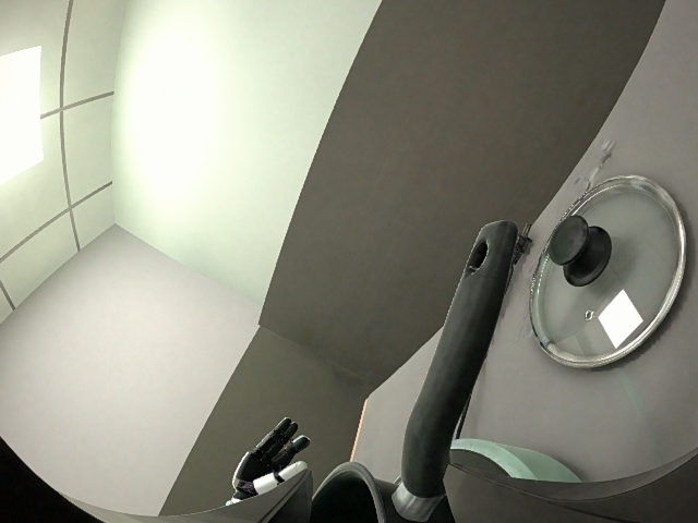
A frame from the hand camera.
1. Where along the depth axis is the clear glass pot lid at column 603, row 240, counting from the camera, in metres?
The clear glass pot lid at column 603, row 240 sits about 0.202 m away.
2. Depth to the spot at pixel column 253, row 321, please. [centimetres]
Around 170.7 cm.
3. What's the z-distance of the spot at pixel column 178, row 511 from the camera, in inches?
The camera is 25.5 in from the spot at pixel column 178, row 511.
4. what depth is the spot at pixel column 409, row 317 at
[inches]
Estimated at 40.1 in.
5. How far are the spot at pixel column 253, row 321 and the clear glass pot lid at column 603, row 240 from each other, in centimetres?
Roughly 173.1 cm in a straight line.
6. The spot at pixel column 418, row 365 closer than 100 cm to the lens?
Yep
